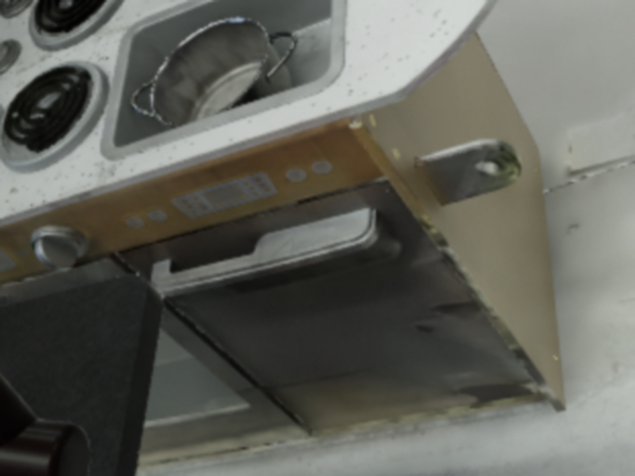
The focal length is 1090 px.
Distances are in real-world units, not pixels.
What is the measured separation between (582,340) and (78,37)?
0.69 meters

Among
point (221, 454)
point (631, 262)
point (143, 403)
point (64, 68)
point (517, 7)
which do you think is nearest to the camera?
point (143, 403)

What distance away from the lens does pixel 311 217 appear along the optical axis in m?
1.02

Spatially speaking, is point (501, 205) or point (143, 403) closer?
point (143, 403)

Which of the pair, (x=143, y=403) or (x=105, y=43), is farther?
(x=105, y=43)

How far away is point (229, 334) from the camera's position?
120.0 centimetres

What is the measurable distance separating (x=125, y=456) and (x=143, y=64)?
567 millimetres

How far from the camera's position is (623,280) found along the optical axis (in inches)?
52.78

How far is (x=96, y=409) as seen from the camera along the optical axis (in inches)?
24.95

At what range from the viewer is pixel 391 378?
1.26m

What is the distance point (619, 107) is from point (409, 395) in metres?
0.51

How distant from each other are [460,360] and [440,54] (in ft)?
1.49

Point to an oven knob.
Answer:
(54, 252)

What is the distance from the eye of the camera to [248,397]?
1.30 meters

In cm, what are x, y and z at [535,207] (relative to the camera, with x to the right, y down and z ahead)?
(27.7, -3.9, 140.1)

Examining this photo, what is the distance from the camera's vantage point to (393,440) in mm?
1369

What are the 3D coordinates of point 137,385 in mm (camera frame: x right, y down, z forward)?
(-106, 86, 638)

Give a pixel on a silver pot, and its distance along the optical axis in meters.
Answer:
(227,78), 1.086 meters

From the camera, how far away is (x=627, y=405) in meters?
1.25
